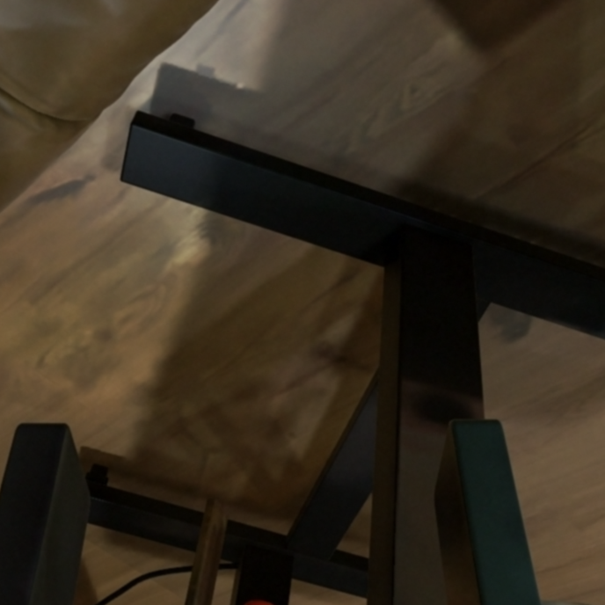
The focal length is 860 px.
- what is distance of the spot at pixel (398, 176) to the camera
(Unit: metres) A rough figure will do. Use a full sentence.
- The camera sees the spot at pixel (398, 176) at a depth of 1.01 m.
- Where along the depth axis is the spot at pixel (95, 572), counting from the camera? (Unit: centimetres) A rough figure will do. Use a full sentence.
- The spot at pixel (95, 572) is at a depth of 167 cm.
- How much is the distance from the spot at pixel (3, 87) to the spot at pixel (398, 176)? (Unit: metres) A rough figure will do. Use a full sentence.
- The vector from the spot at pixel (3, 87) to the spot at pixel (398, 176) has a length of 0.60 m.
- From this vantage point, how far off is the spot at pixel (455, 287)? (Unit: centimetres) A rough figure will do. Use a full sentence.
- Relative to the camera, the spot at pixel (455, 287) sits at a depth of 89 cm.
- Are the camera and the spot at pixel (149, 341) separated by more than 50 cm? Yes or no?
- yes
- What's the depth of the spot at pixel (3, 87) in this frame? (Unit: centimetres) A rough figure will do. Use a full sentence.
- The spot at pixel (3, 87) appears at a camera distance of 48 cm.
